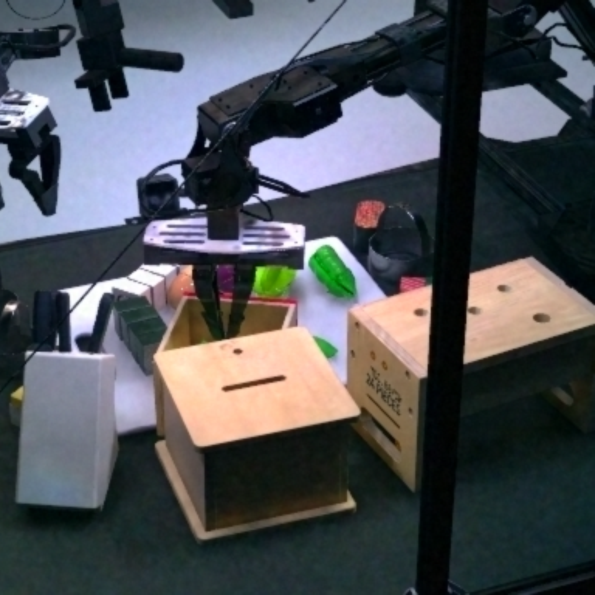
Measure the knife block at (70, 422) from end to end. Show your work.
Physical span ~ 14.2 cm
Endpoints: (64, 509), (75, 352)
Span in the image = sqrt((75 - 64)**2 + (509 - 352)**2) = 157 px
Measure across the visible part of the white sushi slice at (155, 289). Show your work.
Physical span ~ 4.4 cm
Endpoints: (138, 269), (165, 300)
Span in the image = sqrt((165 - 138)**2 + (300 - 269)**2) = 41 px
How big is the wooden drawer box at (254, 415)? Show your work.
Physical span ~ 18.4 cm
Endpoints: (239, 337), (277, 529)
Span in the image = sqrt((277 - 239)**2 + (529 - 337)**2) = 196 px
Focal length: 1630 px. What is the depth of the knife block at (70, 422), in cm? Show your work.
Distance = focal length * physical span / span in the image = 1630 * 14.2 / 157 = 147.4 cm
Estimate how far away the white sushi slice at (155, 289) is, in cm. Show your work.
Distance = focal length * physical span / span in the image = 1630 * 4.4 / 41 = 174.9 cm
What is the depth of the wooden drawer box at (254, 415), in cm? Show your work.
Distance = focal length * physical span / span in the image = 1630 * 18.4 / 196 = 153.0 cm
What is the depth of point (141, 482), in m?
1.522
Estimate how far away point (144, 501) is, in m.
1.498
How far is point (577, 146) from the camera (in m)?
2.076
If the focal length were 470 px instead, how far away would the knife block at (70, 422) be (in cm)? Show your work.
Distance = focal length * physical span / span in the image = 470 * 14.2 / 157 = 42.5 cm
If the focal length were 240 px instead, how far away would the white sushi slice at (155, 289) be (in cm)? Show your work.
Distance = focal length * physical span / span in the image = 240 * 4.4 / 41 = 25.8 cm
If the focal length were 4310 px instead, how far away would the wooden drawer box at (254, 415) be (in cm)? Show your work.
Distance = focal length * physical span / span in the image = 4310 * 18.4 / 196 = 404.6 cm
